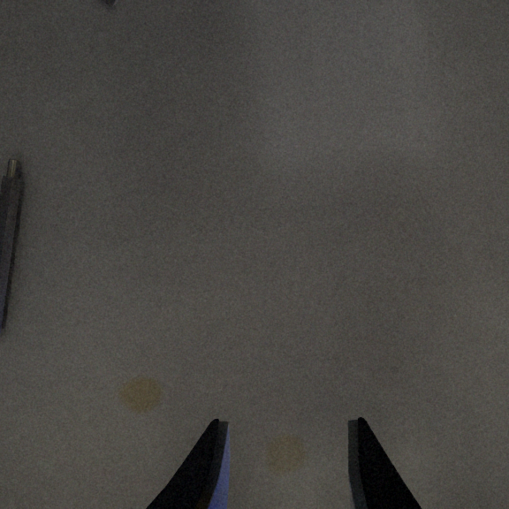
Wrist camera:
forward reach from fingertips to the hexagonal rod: 7.6 centimetres
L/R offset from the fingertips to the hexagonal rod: 7.7 centimetres to the left
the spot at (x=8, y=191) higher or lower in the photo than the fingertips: higher
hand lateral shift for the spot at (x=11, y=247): 7.9 centimetres to the left
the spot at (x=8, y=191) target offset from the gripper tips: 7.8 centimetres to the left, 1.4 centimetres up, 7.6 centimetres forward
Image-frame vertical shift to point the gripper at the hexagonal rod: up
